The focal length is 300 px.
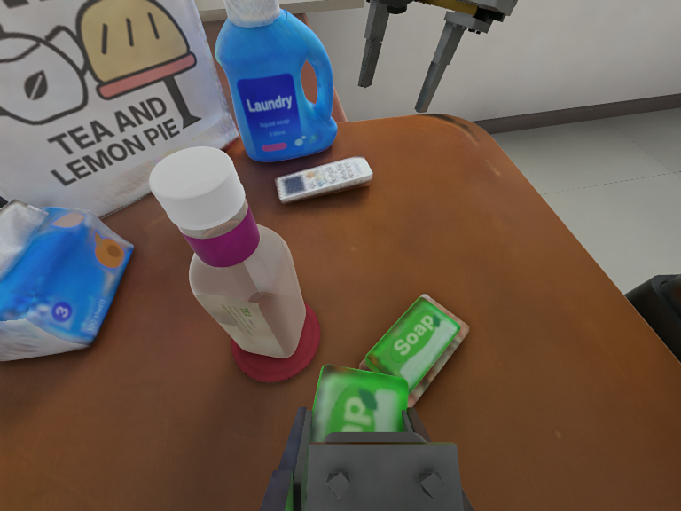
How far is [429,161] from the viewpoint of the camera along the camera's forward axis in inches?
18.22

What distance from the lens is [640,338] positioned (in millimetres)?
300

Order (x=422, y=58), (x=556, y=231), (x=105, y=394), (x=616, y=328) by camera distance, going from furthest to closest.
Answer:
(x=422, y=58) > (x=556, y=231) > (x=616, y=328) > (x=105, y=394)

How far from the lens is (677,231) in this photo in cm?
131.1

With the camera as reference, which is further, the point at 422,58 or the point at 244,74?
the point at 422,58

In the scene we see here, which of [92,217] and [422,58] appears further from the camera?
[422,58]

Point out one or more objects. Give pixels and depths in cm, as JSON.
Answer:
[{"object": "white remote control", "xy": [290, 186], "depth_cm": 41.3}, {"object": "plastic drink bottle", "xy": [254, 262], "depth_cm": 18.5}, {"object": "blue detergent bottle", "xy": [255, 41], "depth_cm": 34.0}, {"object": "small green package", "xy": [403, 354], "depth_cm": 25.4}]

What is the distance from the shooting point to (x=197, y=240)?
0.156 meters

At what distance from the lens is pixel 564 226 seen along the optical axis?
38.4cm

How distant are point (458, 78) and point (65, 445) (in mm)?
1798

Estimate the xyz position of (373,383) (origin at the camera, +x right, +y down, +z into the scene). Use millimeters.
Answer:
(17, 64, 149)

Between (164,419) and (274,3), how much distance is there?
1.425 feet

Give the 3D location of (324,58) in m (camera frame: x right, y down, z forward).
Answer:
(-0.021, -0.257, 0.389)

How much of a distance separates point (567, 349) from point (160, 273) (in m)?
0.447

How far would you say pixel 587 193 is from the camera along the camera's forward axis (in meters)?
1.450

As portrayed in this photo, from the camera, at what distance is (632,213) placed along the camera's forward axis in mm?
1374

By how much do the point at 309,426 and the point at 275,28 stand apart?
397mm

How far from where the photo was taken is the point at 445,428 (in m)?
0.257
